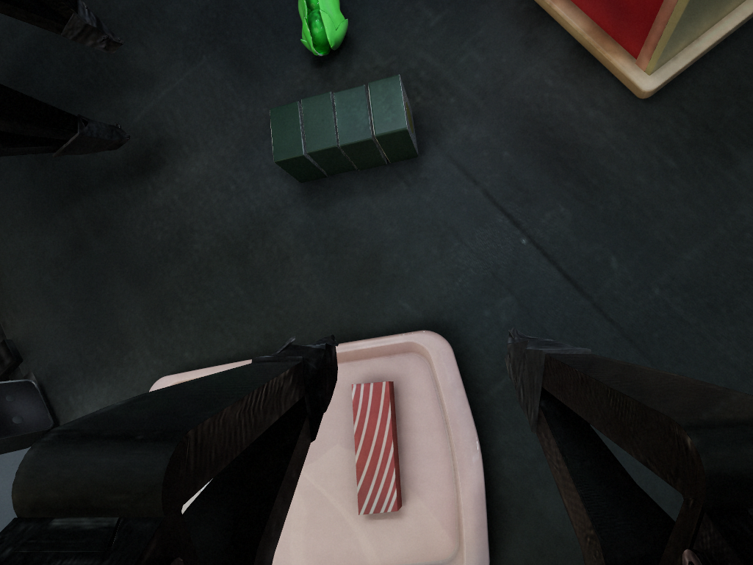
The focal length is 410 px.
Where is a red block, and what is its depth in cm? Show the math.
Location: (375, 466)
Edges: (371, 382), (380, 512)
Size in pixels = sqrt((380 - 371)^2 + (512 - 382)^2) = 130 px
Physical size ≈ 7.5 cm
Depth = focal length * physical size / size in pixels = 410 * 7.5 / 130 = 23.7 cm
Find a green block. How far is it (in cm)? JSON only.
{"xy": [289, 153], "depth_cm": 26.4}
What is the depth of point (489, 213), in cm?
27.2
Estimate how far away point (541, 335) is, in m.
0.255
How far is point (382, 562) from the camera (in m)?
0.251
